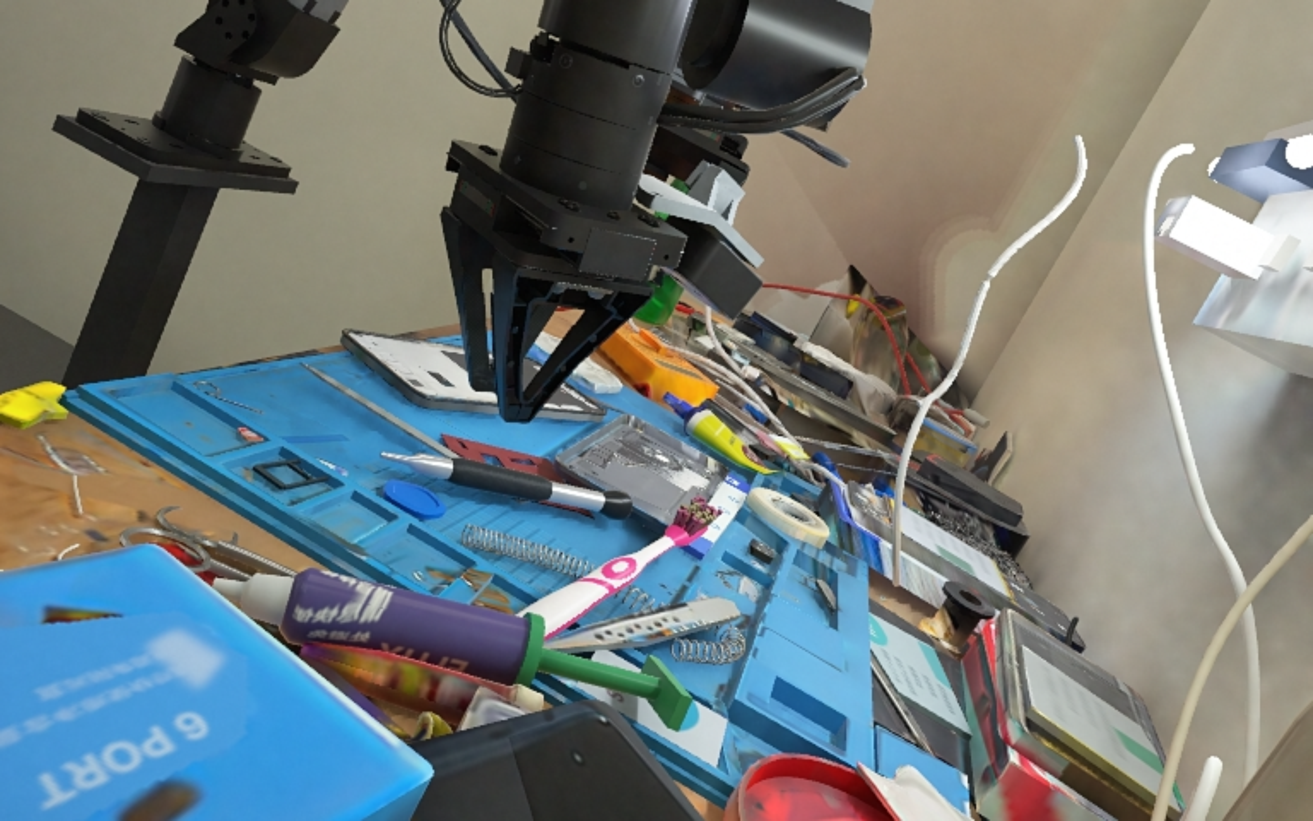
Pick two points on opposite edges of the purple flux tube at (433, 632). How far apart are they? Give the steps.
True size: about 14.2 cm
Edges: (213, 583), (685, 690)
Size in pixels = sqrt((685 - 213)^2 + (690 - 583)^2) = 484 px
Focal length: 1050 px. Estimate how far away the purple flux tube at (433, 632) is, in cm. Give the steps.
Depth = focal length * true size / size in pixels = 1050 * 14.2 / 484 = 30.8 cm
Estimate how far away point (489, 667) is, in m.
0.311
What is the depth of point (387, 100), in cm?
202.2
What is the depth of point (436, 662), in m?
0.307
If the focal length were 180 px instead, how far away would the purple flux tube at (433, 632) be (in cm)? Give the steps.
Depth = focal length * true size / size in pixels = 180 * 14.2 / 484 = 5.3 cm
